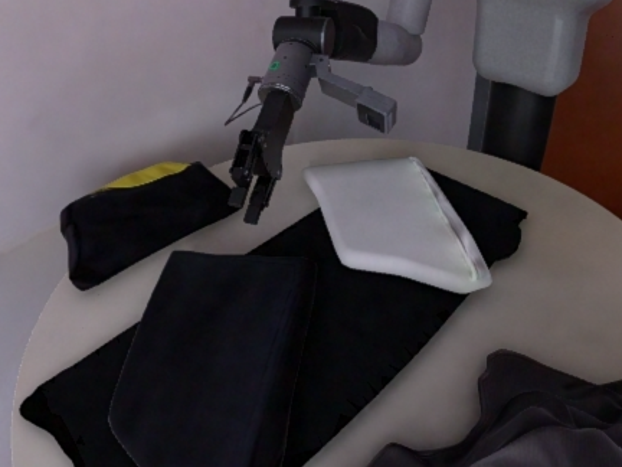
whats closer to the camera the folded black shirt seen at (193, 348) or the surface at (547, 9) The folded black shirt seen at (193, 348), by the look of it.
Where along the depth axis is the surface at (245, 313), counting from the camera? About 14.1 in.
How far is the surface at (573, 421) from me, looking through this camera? About 8.1 in from the camera.
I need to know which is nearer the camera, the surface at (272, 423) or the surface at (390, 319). The surface at (272, 423).
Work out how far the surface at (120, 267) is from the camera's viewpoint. About 17.8 in from the camera.
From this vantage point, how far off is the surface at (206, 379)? Close to 11.9 in.
